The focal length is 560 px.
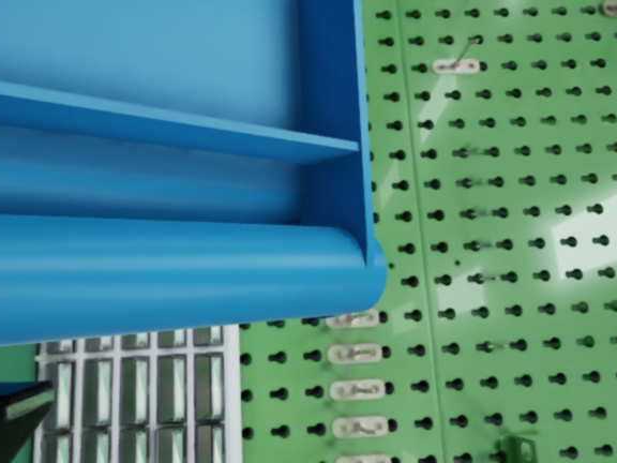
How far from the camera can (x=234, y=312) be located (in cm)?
10.8

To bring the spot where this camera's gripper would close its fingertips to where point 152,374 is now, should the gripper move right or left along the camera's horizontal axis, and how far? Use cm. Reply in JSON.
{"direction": "left", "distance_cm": 9.5}

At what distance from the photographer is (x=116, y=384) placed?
0.637 meters

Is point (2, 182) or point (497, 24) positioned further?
point (497, 24)

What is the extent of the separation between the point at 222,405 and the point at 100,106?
59.3 centimetres

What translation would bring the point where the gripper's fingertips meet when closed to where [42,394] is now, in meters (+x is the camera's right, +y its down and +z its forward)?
(0.015, 0.024, -0.011)

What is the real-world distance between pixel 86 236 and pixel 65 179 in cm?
1.9

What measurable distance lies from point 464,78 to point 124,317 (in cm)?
91.6

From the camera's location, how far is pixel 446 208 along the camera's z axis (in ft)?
2.849

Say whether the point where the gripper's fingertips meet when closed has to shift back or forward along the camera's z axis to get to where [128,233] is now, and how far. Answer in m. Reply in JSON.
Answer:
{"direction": "back", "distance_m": 0.061}

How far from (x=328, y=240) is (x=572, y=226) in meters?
0.848

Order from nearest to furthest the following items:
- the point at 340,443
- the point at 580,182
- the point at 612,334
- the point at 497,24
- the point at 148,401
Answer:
the point at 148,401
the point at 340,443
the point at 612,334
the point at 580,182
the point at 497,24

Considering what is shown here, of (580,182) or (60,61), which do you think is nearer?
(60,61)

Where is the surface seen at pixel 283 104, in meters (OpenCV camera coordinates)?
(-0.006, -0.032, 0.142)

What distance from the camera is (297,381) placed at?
796 millimetres

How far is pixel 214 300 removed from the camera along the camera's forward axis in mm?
103

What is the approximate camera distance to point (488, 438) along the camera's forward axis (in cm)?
79.0

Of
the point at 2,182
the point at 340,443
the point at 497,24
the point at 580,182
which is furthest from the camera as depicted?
the point at 497,24

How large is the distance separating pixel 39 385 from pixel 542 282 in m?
0.820

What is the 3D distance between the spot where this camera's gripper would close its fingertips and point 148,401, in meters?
0.520

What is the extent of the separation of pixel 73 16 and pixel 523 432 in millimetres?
835

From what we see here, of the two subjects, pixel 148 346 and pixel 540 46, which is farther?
pixel 540 46

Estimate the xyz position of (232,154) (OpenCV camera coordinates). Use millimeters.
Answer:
(-17, -18, 130)

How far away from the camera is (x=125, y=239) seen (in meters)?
0.095

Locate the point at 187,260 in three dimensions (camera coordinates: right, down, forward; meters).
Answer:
(-0.021, 0.005, 0.100)

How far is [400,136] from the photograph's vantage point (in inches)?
35.14

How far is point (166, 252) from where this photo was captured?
0.320 ft
